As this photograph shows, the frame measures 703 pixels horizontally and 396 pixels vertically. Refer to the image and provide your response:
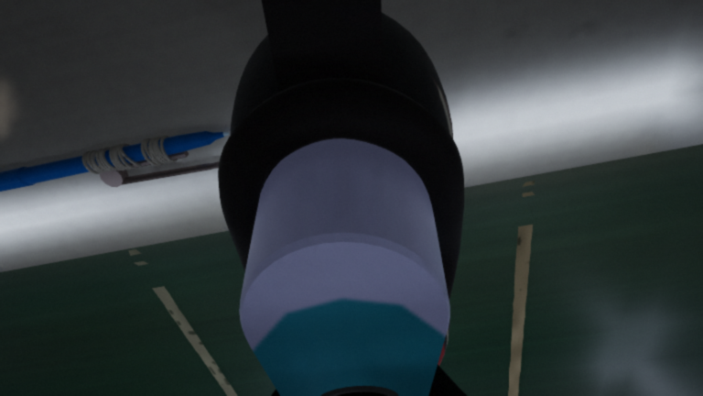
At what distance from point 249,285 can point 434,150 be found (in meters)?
0.028

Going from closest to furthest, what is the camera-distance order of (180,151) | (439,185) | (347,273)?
(347,273), (439,185), (180,151)

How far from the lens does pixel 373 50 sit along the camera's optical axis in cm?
4.1

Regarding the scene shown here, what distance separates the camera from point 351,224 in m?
0.028

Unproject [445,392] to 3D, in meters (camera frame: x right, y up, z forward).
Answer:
(0.020, -0.042, 0.070)

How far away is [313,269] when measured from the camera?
1.14 inches

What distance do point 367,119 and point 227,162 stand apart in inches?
0.80

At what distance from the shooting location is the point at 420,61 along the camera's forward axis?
6.8 centimetres

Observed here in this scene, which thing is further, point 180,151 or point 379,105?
point 180,151

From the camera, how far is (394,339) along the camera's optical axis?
39 mm

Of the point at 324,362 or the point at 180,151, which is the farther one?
the point at 180,151

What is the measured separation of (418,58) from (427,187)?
0.107 feet

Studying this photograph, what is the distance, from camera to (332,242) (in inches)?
1.05

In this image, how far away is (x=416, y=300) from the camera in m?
0.033

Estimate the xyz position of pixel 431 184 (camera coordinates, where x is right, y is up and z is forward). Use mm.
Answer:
(13, 2, 51)

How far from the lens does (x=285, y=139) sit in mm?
38

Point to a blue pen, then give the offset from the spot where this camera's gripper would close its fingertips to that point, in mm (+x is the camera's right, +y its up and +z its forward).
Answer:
(145, 154), offset (-119, 77, 76)
